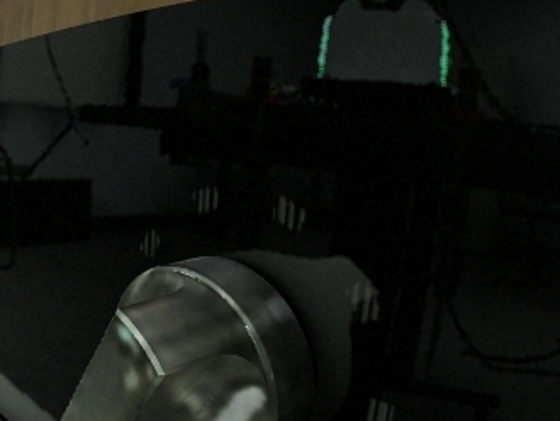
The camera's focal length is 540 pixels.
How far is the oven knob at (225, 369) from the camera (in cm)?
8.0
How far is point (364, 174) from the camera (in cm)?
7.3
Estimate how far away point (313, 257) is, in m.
0.080
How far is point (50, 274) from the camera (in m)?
0.132
